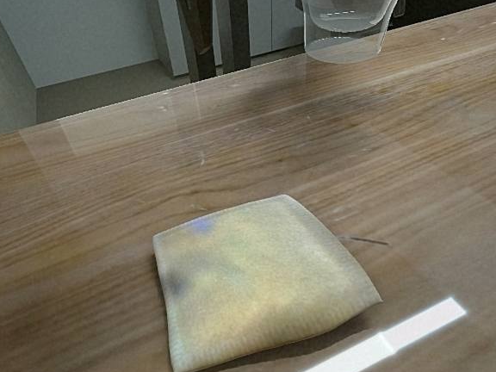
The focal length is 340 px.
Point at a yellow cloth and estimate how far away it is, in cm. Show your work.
Position in the image: (221, 283)
Endpoints: (165, 303), (346, 250)
Size in the image = √((346 − 165)² + (303 − 250)²) = 189 px
Real size ≈ 10.0 cm
Depth = focal length × real size / size in the image = 340 × 10.0 / 189 = 18.0 cm
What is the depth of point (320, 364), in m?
0.158
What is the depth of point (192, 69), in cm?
82.8
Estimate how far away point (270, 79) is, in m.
0.381
